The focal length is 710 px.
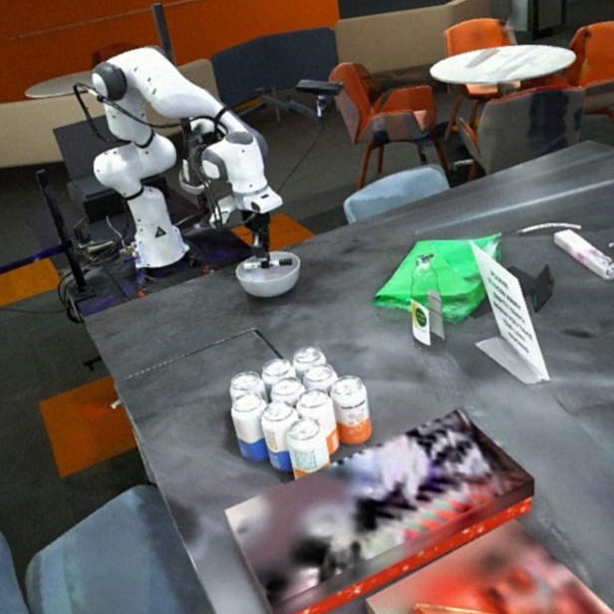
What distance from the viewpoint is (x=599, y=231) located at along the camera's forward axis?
191.7 cm

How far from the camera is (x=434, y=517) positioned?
106.3 cm

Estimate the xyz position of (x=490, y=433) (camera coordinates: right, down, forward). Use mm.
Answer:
(337, 231, 1304)

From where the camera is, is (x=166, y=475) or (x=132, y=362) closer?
(x=166, y=475)

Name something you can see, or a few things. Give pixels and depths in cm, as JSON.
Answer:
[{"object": "flat rectangular box", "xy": [291, 550], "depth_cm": 105.1}]

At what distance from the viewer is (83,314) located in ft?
7.315

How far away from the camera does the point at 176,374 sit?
1.632m

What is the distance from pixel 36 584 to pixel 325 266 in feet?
3.494

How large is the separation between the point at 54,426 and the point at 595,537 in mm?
2651

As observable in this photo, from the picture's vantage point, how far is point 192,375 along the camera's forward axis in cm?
161.8

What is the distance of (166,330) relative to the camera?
1813 mm

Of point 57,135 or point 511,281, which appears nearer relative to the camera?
point 511,281

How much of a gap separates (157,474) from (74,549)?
50.8 cm

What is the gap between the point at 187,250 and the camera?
8.141 feet

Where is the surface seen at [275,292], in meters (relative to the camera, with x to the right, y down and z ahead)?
(-0.081, -0.037, 1.844)

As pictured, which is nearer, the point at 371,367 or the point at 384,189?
the point at 371,367

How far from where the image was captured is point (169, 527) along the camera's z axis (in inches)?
67.45

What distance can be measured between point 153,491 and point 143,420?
36.6cm
